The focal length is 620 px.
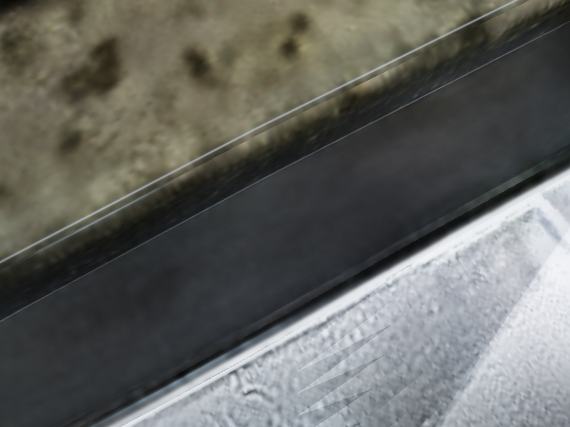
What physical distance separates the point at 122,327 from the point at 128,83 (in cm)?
8.1

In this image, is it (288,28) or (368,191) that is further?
(368,191)

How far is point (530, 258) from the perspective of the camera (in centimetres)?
27.7

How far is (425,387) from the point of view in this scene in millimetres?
259

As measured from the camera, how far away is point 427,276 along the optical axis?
273 millimetres

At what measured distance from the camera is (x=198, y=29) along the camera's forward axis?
14.0cm

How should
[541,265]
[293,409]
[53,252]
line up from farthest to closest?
[541,265] → [293,409] → [53,252]

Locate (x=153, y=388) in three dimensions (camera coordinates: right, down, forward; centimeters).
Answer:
(-5.3, 7.2, 25.4)

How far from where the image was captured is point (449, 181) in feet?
0.773

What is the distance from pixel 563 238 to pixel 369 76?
7.36 inches

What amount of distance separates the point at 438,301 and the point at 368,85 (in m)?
0.158

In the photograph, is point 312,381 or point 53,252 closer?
point 53,252

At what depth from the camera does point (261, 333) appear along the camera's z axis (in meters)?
0.263

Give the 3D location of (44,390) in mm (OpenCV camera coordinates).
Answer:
(-75, 55, 197)

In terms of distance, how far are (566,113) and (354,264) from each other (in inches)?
4.11

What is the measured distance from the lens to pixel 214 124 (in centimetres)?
13.1

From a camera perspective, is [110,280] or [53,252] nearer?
[53,252]

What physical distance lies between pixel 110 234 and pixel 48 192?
0.047 ft

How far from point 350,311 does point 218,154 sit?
154 mm

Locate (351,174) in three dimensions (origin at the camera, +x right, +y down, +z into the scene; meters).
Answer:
(0.019, -0.011, 0.180)

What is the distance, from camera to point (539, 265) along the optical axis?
0.276m

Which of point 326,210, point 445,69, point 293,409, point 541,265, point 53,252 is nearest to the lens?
point 53,252

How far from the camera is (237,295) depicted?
0.715 ft
